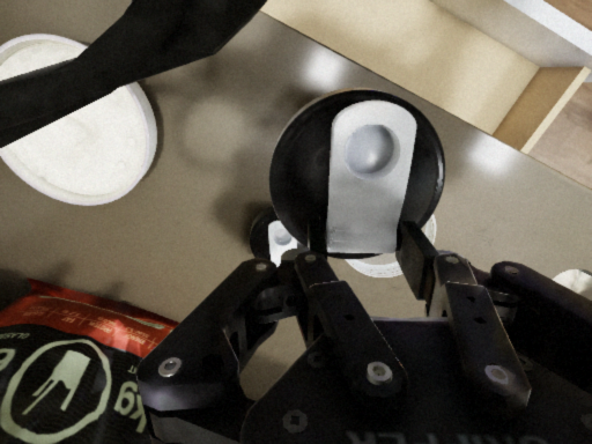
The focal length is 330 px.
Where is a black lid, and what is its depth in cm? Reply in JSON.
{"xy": [389, 143], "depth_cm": 14.5}
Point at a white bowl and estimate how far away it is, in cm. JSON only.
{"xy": [149, 135], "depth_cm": 33.3}
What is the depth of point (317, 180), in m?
0.159
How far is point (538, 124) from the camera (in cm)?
46.8
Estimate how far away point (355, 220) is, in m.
0.154
